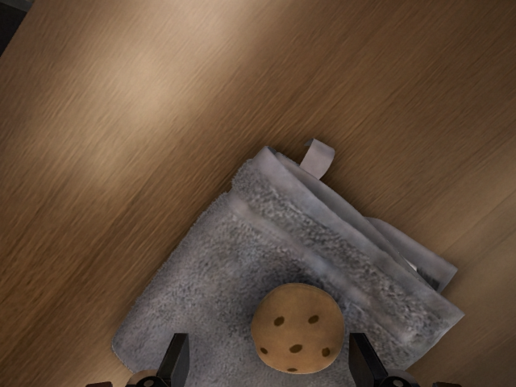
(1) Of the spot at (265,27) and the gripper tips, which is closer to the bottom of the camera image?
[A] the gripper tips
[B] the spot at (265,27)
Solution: A
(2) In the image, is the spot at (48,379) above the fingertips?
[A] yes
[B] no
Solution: B
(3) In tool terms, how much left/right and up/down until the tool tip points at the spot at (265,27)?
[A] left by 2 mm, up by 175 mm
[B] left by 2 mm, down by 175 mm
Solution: A
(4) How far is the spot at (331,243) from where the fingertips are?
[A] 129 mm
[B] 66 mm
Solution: B
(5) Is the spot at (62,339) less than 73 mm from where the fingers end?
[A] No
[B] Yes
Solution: A
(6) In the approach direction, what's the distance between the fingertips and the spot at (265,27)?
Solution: 13 mm
